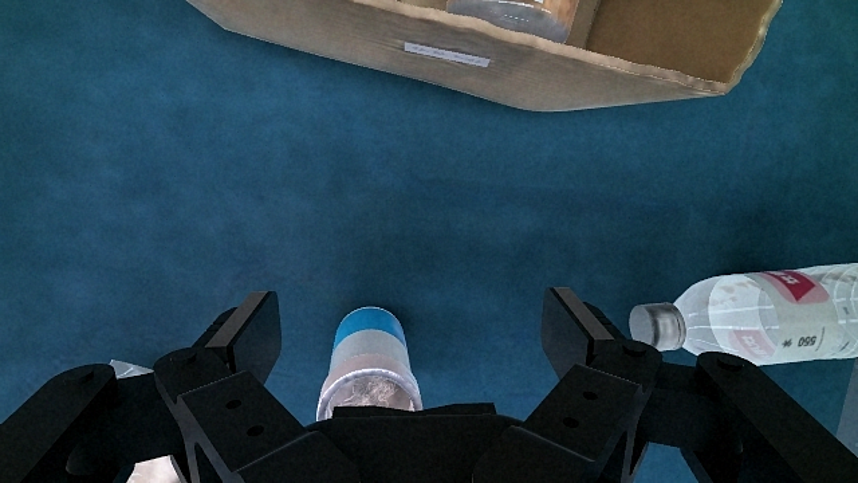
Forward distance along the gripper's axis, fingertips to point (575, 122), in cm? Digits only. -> 17.3
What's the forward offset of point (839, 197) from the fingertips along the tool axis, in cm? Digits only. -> 18.4
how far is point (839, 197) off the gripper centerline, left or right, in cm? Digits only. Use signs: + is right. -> 32.2
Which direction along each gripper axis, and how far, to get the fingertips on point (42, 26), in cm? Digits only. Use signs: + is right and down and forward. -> (-21.0, -10.9, 15.4)
